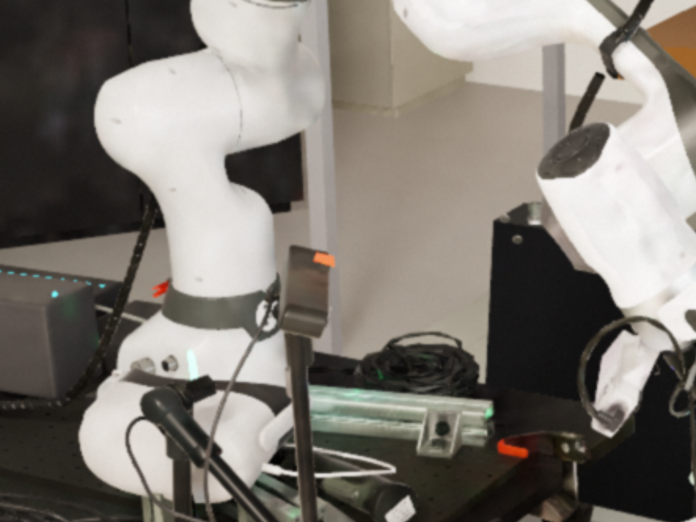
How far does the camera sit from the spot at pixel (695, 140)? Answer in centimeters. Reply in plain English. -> About 187 cm from the camera.
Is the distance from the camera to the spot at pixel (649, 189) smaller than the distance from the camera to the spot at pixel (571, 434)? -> Yes.
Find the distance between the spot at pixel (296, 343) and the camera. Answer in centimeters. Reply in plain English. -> Somewhere near 195 cm.
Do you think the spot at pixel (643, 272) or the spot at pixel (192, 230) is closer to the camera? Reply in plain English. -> The spot at pixel (643, 272) is closer to the camera.
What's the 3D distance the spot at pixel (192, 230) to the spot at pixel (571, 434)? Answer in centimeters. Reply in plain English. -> 45 cm
